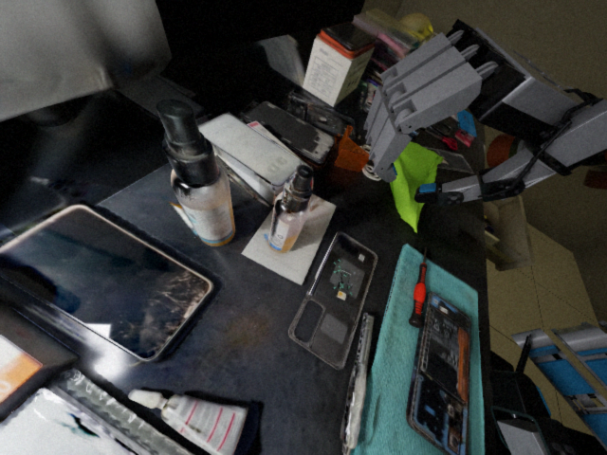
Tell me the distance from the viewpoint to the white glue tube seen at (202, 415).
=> Approx. 13.5 centimeters
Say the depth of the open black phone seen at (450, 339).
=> Approx. 23.0 centimeters
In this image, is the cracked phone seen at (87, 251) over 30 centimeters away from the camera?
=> No
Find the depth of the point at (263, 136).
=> Approx. 27.1 centimeters
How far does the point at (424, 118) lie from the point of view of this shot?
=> Approx. 16.9 centimeters
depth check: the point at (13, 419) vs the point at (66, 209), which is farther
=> The point at (66, 209)
